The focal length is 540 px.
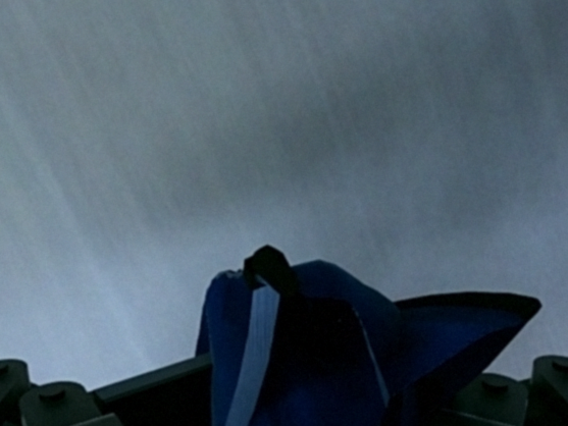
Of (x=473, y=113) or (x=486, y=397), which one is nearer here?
(x=486, y=397)

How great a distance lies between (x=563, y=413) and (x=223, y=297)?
0.07 m

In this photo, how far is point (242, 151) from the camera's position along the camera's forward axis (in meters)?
0.21

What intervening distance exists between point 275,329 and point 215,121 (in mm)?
123

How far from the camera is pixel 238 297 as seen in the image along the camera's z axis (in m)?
0.12

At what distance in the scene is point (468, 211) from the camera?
21.4 cm

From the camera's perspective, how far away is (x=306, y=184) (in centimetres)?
21.3

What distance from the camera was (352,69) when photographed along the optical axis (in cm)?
20.7

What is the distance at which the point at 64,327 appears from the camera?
0.22m

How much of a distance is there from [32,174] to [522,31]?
192 millimetres

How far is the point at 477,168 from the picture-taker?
0.693 feet

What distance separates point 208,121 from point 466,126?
0.319 feet

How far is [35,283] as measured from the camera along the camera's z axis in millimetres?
220

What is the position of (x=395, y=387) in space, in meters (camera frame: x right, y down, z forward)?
(0.019, 0.030, 0.091)

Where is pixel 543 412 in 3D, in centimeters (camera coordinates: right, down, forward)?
(5.1, 3.9, 10.4)

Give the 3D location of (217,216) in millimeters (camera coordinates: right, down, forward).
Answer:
(-26, 2, 215)

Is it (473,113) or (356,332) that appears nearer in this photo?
(356,332)

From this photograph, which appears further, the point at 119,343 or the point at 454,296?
the point at 119,343

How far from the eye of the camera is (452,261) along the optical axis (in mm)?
216

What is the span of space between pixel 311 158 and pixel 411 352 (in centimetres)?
12.5

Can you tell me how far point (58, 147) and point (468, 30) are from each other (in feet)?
0.52
